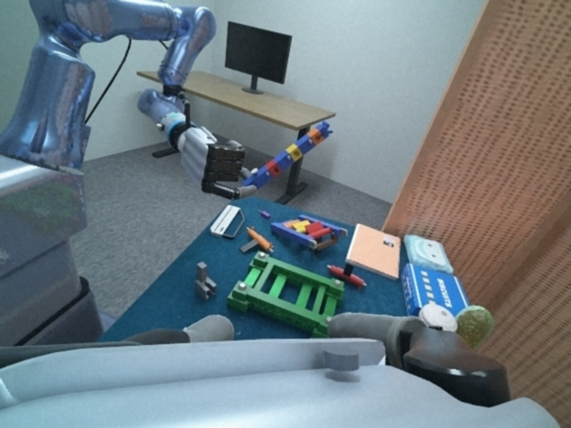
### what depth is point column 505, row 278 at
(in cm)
103.9 centimetres.

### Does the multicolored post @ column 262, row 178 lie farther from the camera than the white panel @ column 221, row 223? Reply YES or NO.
NO.

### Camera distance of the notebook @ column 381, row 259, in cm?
85.2 centimetres.

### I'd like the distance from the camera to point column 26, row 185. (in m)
0.401 metres.

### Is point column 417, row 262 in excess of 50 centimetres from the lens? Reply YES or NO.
YES.

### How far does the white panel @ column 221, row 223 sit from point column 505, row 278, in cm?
101.4 centimetres.

